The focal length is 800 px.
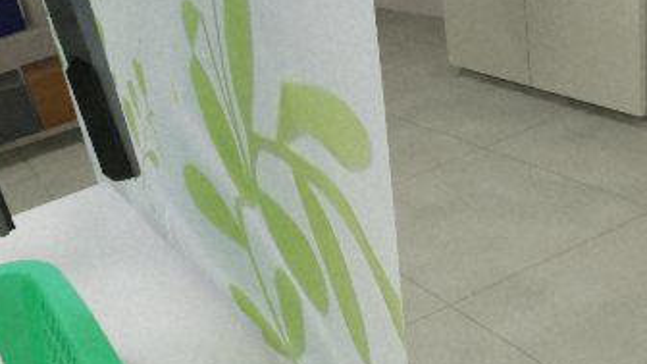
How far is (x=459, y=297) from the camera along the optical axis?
1877mm

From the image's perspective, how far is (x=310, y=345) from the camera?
46.7cm

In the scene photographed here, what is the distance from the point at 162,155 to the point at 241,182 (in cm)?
14.6

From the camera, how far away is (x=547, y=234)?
81.49 inches

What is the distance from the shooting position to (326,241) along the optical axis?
1.326 feet

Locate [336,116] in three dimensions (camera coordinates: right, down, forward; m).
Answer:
(0.004, -0.028, 0.351)

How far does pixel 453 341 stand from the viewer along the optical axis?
1.734 meters

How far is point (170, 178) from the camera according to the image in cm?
61.3

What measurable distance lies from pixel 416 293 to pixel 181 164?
1.401 metres

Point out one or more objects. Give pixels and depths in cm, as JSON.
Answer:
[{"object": "green basket", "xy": [45, 341], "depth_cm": 46.8}]

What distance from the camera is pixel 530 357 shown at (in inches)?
65.33

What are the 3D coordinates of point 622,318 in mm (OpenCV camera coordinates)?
(580, 273, 1733)

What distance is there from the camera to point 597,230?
80.81 inches
